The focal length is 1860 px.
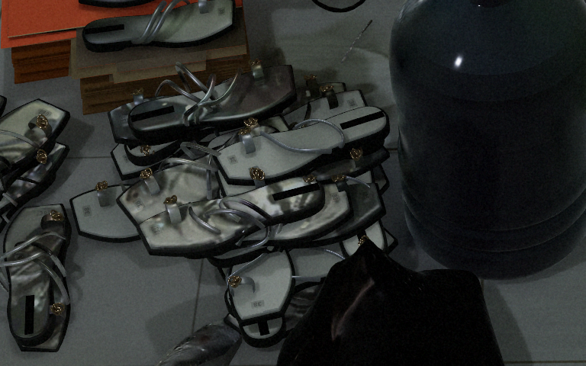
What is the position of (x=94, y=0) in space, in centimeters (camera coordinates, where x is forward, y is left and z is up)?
(290.2, 30.9, 28.5)

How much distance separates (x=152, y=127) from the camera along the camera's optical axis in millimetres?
2712

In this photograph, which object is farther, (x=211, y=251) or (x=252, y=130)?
(x=252, y=130)

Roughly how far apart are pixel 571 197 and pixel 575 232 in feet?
0.263

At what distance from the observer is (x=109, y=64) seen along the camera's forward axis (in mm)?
2826

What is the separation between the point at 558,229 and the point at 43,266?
71.1cm

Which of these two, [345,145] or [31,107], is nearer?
[345,145]

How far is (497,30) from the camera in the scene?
230.0 cm

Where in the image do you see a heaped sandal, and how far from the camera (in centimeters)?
[269,293], 250.8 centimeters

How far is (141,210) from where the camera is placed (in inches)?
104.09

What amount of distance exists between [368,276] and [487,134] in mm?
243

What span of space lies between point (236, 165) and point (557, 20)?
1.730ft

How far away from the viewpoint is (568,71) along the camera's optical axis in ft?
7.582

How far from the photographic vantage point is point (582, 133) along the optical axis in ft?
7.930

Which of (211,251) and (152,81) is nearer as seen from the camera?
(211,251)

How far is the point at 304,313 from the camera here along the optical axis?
8.362 ft

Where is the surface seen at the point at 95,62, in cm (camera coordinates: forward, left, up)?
(282.9, 30.0, 18.4)

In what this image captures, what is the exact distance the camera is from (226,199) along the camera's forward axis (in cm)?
253.7
